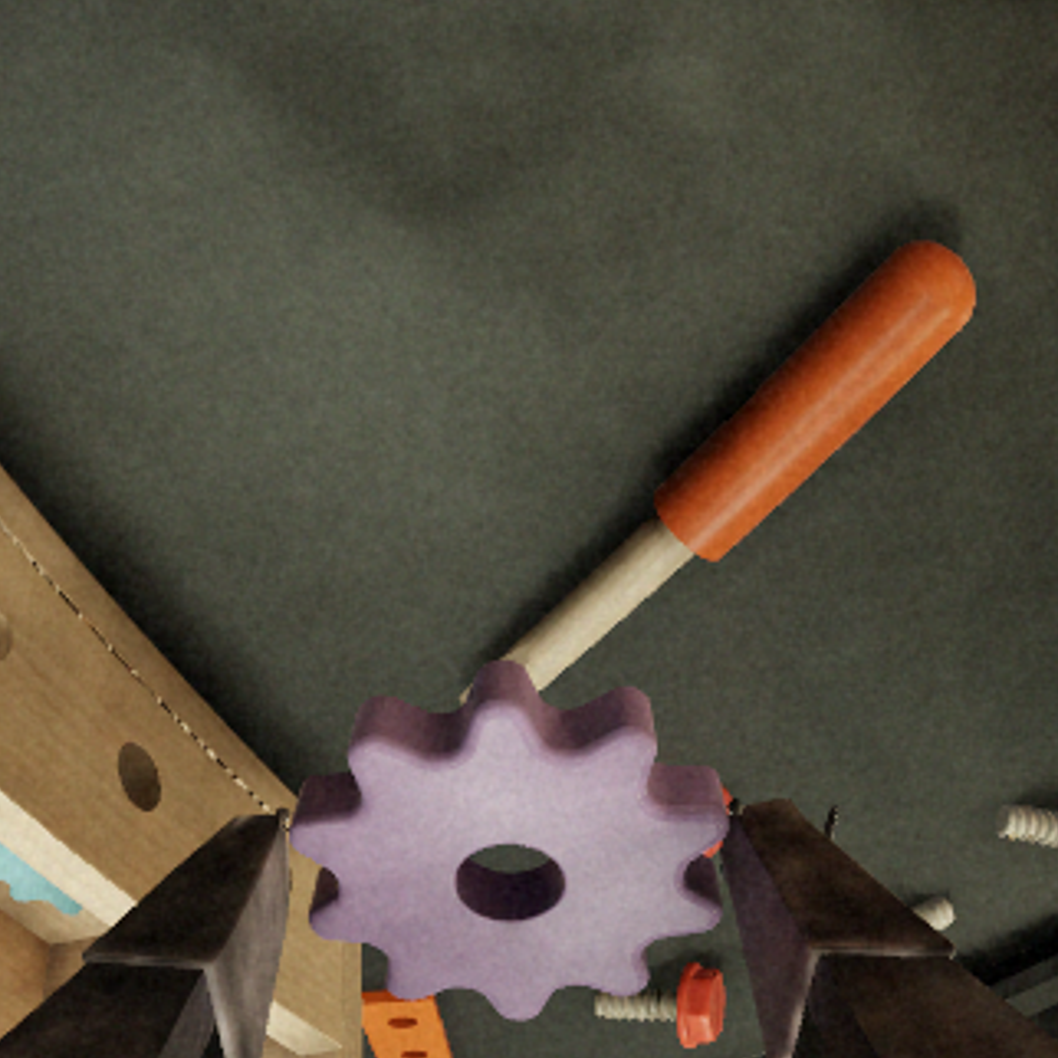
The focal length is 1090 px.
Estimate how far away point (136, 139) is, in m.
0.177
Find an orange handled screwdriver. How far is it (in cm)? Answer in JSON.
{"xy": [685, 501], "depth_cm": 21.7}
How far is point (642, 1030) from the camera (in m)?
0.414
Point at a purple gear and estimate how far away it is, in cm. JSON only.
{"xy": [501, 938], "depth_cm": 12.7}
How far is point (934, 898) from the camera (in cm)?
37.0
